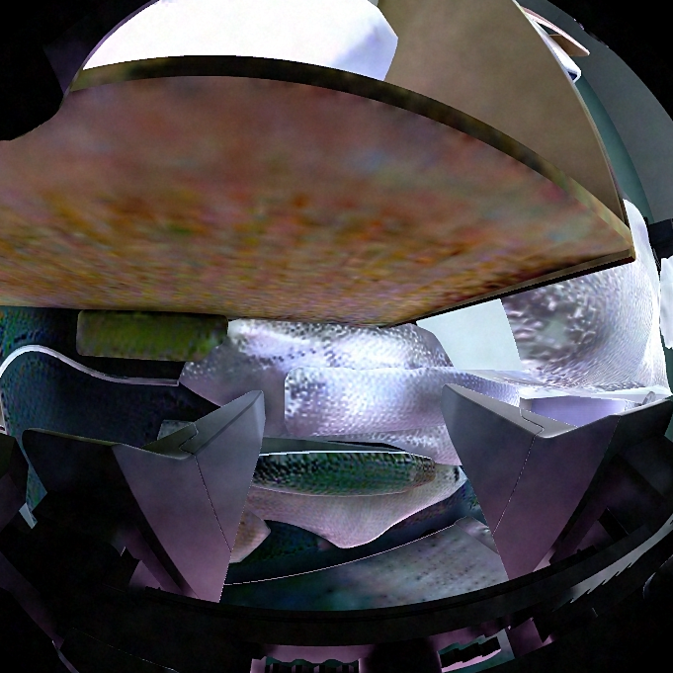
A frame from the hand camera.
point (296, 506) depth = 117mm.
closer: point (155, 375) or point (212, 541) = Point (212, 541).
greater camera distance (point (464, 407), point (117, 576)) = Point (464, 407).
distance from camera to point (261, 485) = 100mm.
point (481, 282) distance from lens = 50mm.
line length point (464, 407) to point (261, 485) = 76mm.
